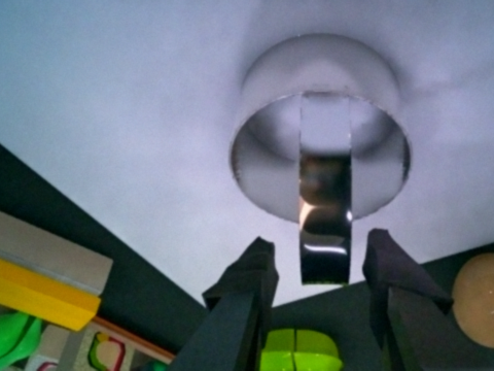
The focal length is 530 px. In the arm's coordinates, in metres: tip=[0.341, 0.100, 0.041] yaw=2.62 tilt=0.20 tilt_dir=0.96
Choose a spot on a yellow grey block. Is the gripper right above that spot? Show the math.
Yellow grey block: pixel (29, 238)
Where the gripper would land: (320, 109)
Offset right in the image ≈ -0.149 m
Offset up in the image ≈ -0.084 m
Image right, in the arm's axes = (cos(yaw), sin(yaw)) = (cos(2.62), sin(2.62)) = (-0.867, 0.498)
Image up, in the arm's axes = (-sin(yaw), cos(yaw)) = (-0.498, -0.867)
Move = offset right × image right + offset up × image up = -0.149 × (-0.867, 0.498) + (-0.084) × (-0.498, -0.867) = (0.171, -0.001) m
Goal = tip + move = (0.341, 0.100) + (0.171, -0.001) = (0.512, 0.099) m
Distance to move = √(0.171² + (-0.001)²) = 0.171 m
Lined up (within 0.02 m)? 0.171 ≥ 0.02, so no
